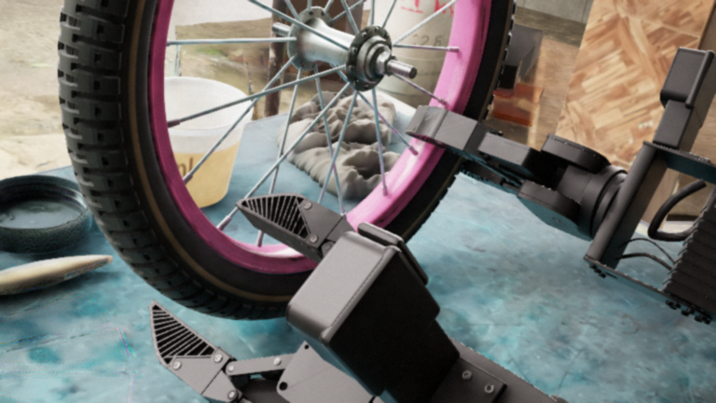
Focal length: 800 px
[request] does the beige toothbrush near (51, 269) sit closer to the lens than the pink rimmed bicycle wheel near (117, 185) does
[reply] no
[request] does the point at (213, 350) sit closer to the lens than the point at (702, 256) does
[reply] yes
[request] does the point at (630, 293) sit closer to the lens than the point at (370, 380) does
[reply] no
